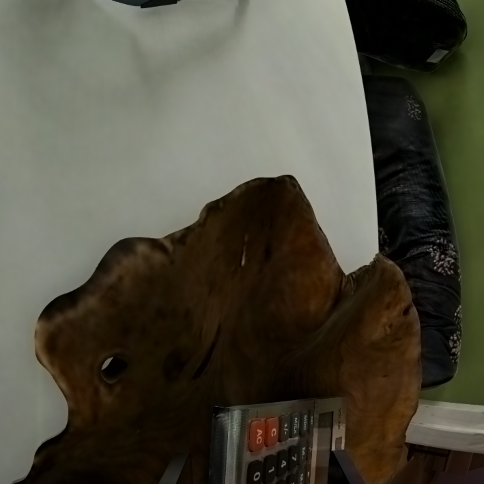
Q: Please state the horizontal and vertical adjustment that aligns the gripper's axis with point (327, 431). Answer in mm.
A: right 50 and down 24
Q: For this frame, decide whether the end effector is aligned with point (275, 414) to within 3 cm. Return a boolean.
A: true
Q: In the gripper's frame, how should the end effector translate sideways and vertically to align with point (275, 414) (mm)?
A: right 8 and up 17
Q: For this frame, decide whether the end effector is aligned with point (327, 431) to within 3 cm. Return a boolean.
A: false
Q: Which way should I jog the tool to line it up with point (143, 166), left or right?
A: left
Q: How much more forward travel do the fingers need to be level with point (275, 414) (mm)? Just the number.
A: 24
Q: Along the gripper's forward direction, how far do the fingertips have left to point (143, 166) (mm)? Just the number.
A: 13
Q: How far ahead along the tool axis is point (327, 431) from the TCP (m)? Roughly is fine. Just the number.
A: 0.08
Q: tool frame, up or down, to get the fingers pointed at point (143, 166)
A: up
